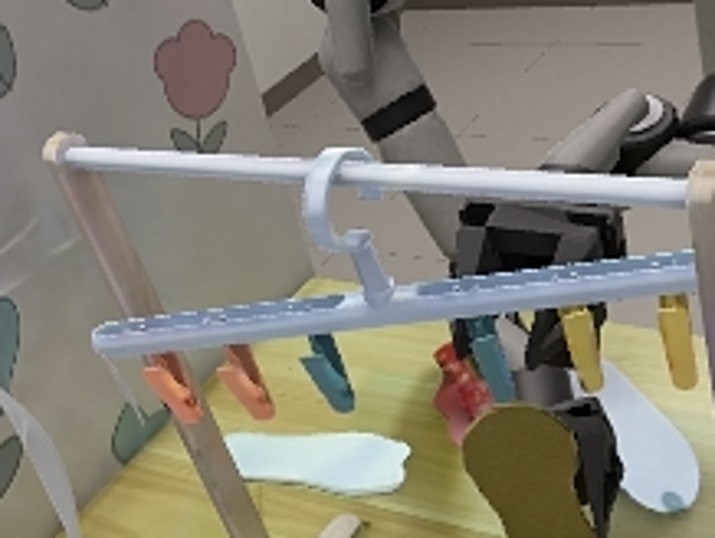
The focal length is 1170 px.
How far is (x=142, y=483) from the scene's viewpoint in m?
1.186

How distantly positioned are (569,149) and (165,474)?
2.054ft

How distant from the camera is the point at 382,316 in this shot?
0.661m

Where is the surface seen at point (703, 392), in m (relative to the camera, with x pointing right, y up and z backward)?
(0.319, -0.114, -1.062)

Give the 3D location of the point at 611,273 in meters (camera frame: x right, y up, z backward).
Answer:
(0.140, -0.003, -0.638)

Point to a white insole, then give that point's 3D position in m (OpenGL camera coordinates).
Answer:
(316, 467), at (-0.040, -0.193, -1.123)

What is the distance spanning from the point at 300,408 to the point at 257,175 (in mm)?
602

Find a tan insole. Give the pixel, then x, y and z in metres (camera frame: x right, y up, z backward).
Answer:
(549, 536), at (0.136, -0.190, -0.818)

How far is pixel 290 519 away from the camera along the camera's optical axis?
3.529 feet

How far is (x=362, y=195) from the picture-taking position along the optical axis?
25.74 inches

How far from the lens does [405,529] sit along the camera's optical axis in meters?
1.021

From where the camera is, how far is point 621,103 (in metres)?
0.745

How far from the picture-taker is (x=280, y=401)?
1239mm

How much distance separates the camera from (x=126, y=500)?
46.11 inches

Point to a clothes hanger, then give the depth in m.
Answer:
[336, 316], 0.669 m
